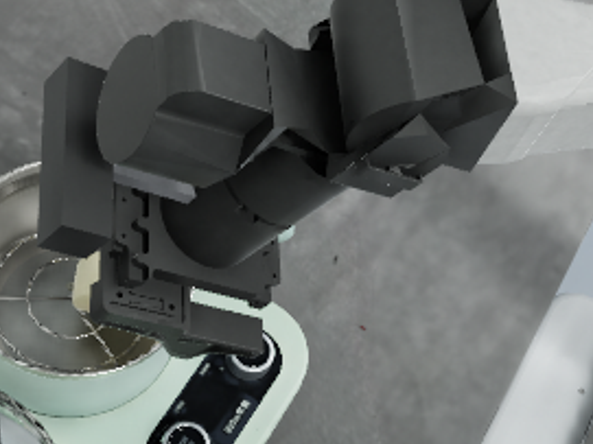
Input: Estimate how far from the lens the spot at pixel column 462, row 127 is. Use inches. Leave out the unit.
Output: 19.4
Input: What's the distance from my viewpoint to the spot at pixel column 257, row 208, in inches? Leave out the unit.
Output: 21.9
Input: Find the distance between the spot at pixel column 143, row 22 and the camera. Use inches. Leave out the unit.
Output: 40.7
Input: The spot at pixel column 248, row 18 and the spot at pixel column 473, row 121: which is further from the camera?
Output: spot at pixel column 248, row 18
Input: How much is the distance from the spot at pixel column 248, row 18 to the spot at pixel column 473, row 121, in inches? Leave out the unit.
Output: 23.6
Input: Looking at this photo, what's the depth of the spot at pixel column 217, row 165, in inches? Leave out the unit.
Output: 20.1
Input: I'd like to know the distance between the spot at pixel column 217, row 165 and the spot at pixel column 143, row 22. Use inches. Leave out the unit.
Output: 21.7
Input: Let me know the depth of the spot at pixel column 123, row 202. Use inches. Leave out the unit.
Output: 23.4
